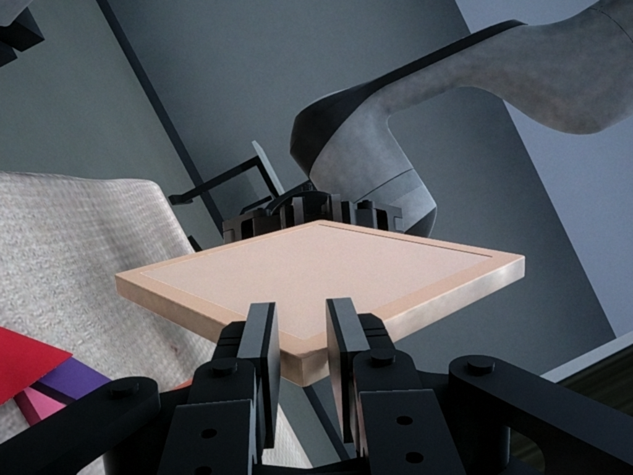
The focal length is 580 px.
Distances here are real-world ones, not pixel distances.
> Tell me how far it is between the spot at pixel x=307, y=360 and the spot at pixel x=331, y=325.
0.021 meters
> Is the camera closer to the spot at pixel x=622, y=470 than to the spot at pixel x=471, y=252?
Yes
> Tell me how far it is between the spot at pixel x=409, y=248 and the spot at pixel x=457, y=431.
0.150 meters
